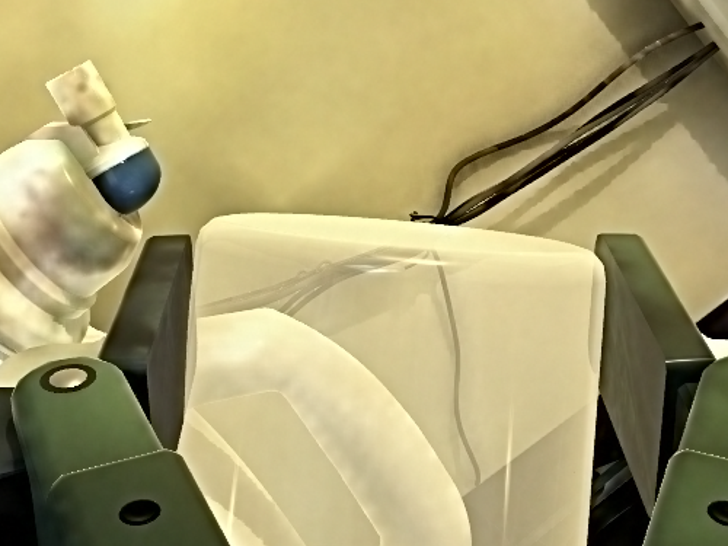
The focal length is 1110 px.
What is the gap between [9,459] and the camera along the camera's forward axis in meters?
0.114

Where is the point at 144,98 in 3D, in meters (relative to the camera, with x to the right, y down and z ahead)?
(-0.126, -0.101, 0.631)

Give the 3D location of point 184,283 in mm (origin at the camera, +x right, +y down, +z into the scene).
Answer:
(-25, 1, 153)

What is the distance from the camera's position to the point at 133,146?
10.05 inches

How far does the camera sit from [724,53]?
0.586 meters

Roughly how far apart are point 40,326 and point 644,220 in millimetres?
448

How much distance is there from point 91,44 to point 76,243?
16.18 inches

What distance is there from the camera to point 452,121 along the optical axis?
626 millimetres

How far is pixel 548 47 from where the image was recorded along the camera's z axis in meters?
0.616

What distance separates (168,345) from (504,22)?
0.507 m

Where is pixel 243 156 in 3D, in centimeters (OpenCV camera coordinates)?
(-6.9, -6.7, 63.5)

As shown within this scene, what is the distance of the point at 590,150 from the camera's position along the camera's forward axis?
2.052 ft

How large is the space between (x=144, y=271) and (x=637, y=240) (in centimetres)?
6.7

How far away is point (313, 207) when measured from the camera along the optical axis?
63.8 centimetres

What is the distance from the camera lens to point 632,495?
1091mm

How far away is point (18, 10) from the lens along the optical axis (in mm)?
625
